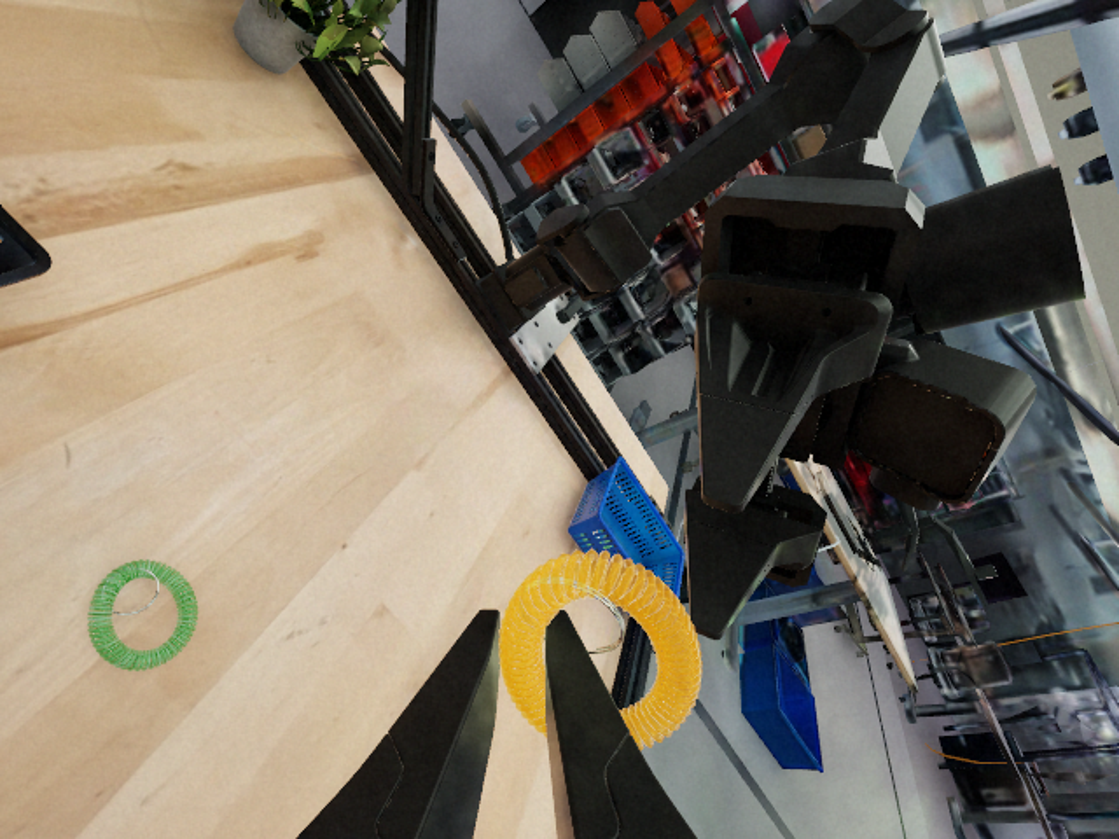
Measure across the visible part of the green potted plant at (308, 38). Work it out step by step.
Physical span ≈ 12.0 cm
Endpoints: (236, 38), (382, 38)
Span in pixels = 382 - 236 = 146 px
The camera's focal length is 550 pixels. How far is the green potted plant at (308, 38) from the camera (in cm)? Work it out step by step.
Distance = focal length × physical span / span in pixels = 550 × 12.0 / 146 = 45.2 cm
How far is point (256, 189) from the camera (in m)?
0.426
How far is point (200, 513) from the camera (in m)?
0.307
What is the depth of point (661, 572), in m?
0.658
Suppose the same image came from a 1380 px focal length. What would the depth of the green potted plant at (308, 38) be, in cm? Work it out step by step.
Distance = focal length × physical span / span in pixels = 1380 × 12.0 / 146 = 113.4 cm
